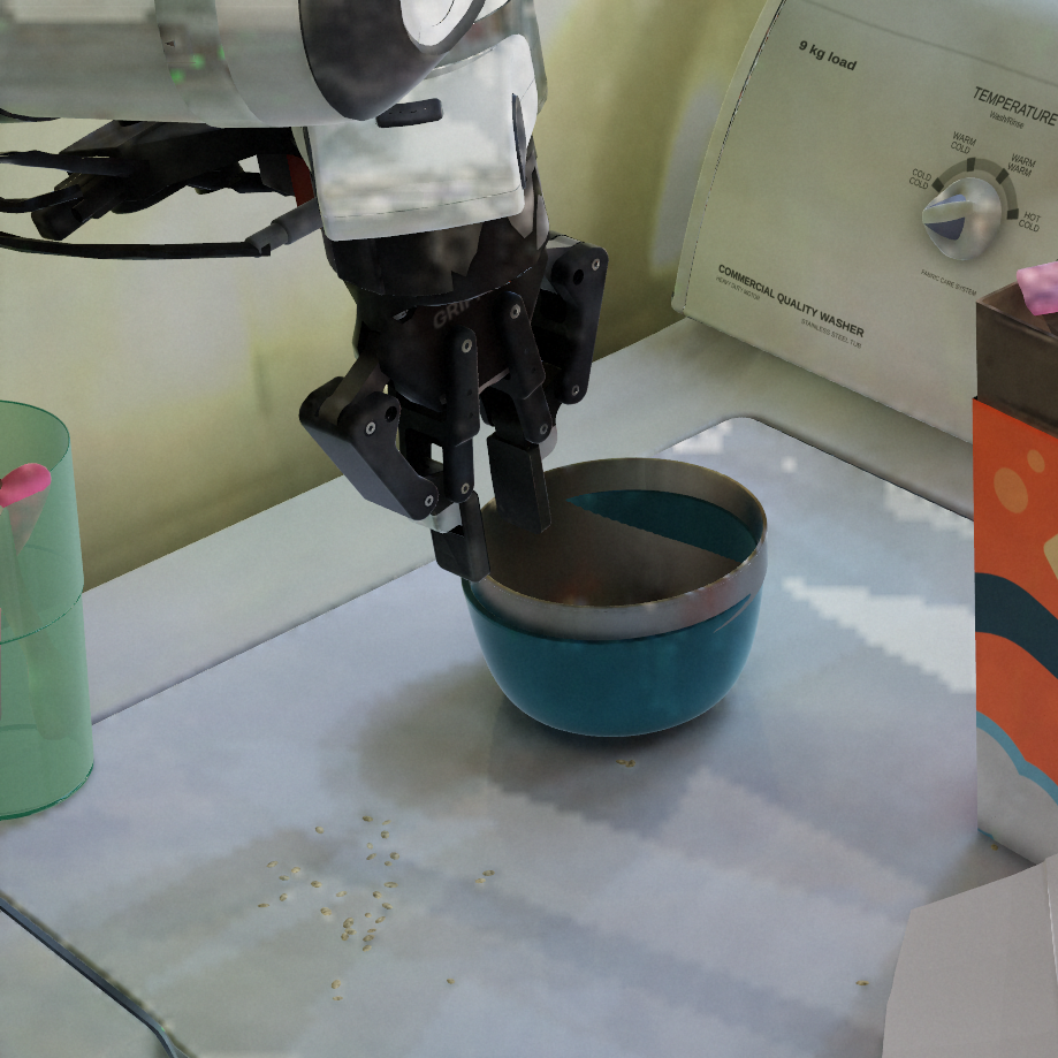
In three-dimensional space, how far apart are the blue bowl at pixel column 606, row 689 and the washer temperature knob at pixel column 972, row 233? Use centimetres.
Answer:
30 centimetres
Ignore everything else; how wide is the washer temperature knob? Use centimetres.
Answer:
3 centimetres
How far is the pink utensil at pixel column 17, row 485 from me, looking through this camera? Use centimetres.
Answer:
119 centimetres
